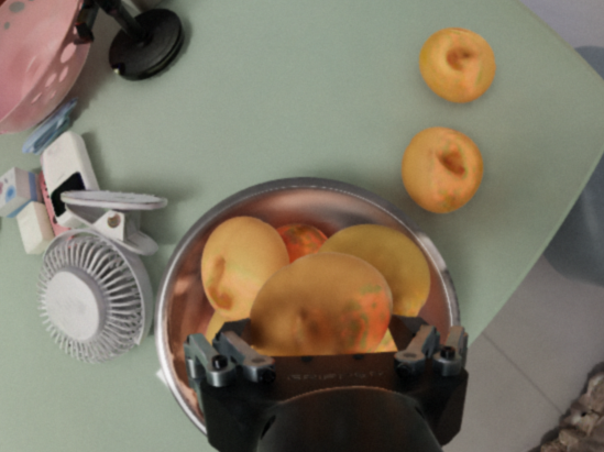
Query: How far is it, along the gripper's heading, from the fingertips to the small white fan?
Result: 9.7 cm
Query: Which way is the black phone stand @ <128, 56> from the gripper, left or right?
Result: Left
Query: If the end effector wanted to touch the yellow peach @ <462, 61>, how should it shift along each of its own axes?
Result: 15.6 cm to the right, 23.2 cm up, 10.6 cm forward
